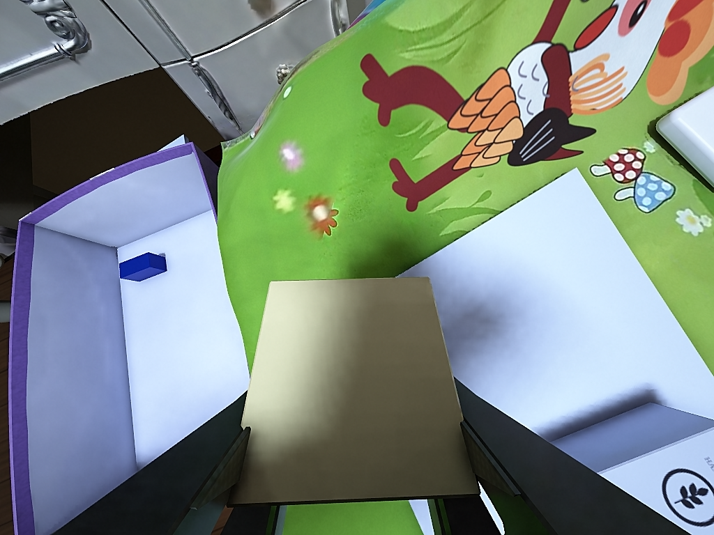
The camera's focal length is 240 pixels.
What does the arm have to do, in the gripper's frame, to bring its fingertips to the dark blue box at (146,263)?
left 28.4 centimetres, down 5.5 centimetres, forward 24.2 centimetres
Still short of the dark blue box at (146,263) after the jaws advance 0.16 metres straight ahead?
yes
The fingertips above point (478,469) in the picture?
yes
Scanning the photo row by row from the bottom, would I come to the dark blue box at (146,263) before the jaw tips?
no
